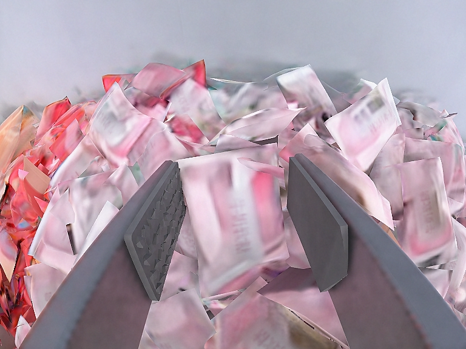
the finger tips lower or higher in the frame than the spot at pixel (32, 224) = higher
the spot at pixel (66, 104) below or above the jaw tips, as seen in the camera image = above
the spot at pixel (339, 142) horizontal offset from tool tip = 2.3 inches right
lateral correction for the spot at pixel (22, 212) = 7.6 inches left
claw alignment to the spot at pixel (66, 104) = 7.6 inches left, then 1.6 inches up
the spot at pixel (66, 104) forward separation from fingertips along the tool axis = 5.0 inches
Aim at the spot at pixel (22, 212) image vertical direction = down
